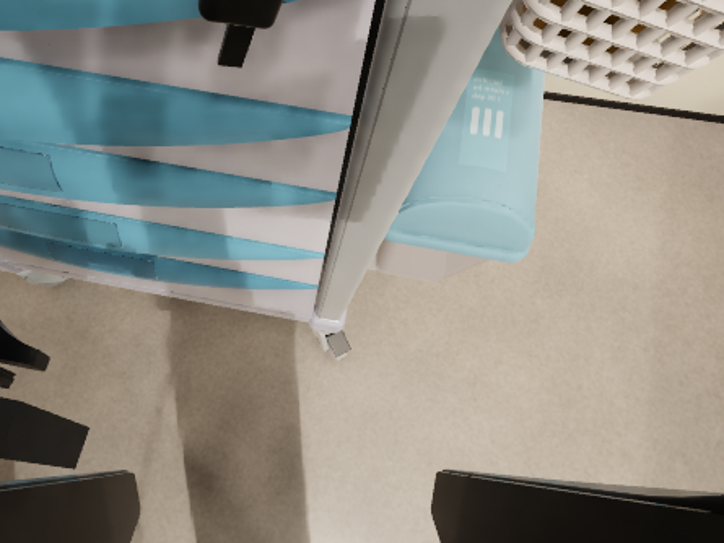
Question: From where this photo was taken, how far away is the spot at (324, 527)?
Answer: 83.7 centimetres.

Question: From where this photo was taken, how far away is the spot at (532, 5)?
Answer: 26.6 centimetres.

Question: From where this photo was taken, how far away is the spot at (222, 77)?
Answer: 19.9 centimetres.

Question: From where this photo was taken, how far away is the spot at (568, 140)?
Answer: 111.8 centimetres.

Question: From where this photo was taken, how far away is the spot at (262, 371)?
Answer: 89.1 centimetres.

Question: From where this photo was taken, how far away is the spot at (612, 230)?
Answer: 107.3 centimetres.

